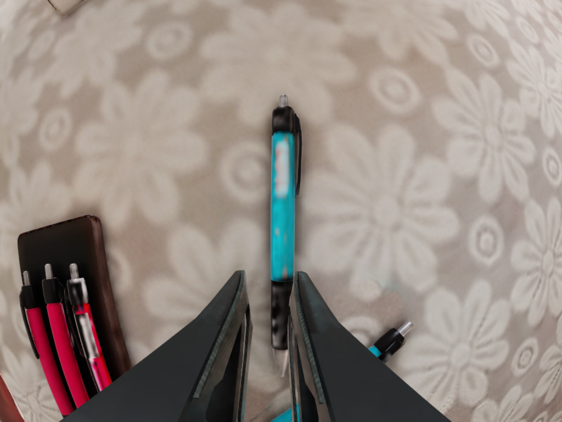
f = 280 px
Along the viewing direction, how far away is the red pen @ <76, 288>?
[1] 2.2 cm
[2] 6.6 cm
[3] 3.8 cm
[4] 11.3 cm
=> 4
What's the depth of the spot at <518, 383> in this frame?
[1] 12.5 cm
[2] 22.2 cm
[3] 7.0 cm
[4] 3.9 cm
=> 1
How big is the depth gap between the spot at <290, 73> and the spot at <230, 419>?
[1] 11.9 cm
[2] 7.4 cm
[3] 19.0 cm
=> 2
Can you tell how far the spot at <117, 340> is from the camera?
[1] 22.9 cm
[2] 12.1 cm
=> 2
